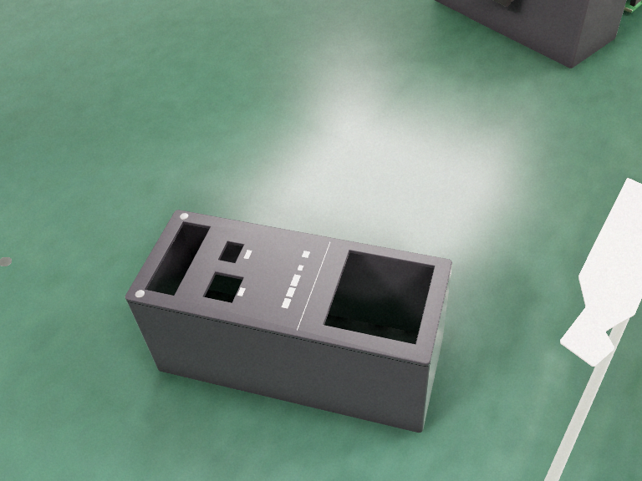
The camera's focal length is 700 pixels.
Is the dark grey enclosure at (277, 314) less than 8.5cm away from where the picture was taken? Reply YES or NO.
Answer:
NO
Which of these is closer to the viewer: pixel (390, 166) or pixel (328, 472)?
Answer:
pixel (328, 472)
What's the range from the camera to pixel (422, 124)? Roughly is fine.
Answer:
around 33cm
Could you tell me how far apart pixel (634, 219) and the dark grey enclosure at (277, 314) really are? Roughly is fine.
Answer:
around 16cm
